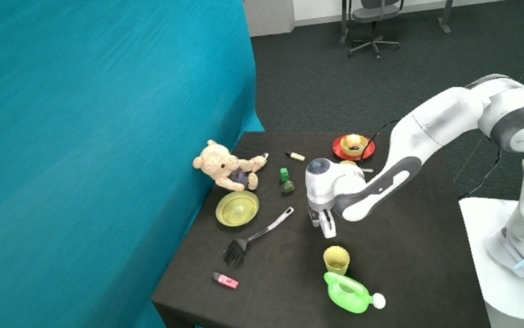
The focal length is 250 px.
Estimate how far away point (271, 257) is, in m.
0.901
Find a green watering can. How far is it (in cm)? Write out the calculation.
Location: (338, 291)
Edge pixels: (345, 308), (358, 282)
Apparent size = √((358 − 345)² + (308 − 282)²) = 29 px
True size ≈ 8.4 cm
Depth = focal length × true size ÷ apparent size = 250 × 8.4 ÷ 29 = 72.4 cm
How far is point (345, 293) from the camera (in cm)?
69.4
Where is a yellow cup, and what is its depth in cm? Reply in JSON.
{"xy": [338, 264], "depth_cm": 83.4}
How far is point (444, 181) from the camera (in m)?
0.992
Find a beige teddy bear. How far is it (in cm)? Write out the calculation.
Location: (219, 166)
Edge pixels: (194, 159), (254, 173)
Apparent size = √((254 − 194)² + (173 − 159)²) = 62 px
True size ≈ 26.4 cm
Depth = focal length × true size ÷ apparent size = 250 × 26.4 ÷ 62 = 106.5 cm
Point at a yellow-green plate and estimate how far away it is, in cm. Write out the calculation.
Location: (231, 204)
Edge pixels: (217, 218), (257, 198)
Apparent size = √((257 − 217)² + (218 − 198)²) = 45 px
True size ≈ 19.0 cm
Depth = focal length × true size ÷ apparent size = 250 × 19.0 ÷ 45 = 105.6 cm
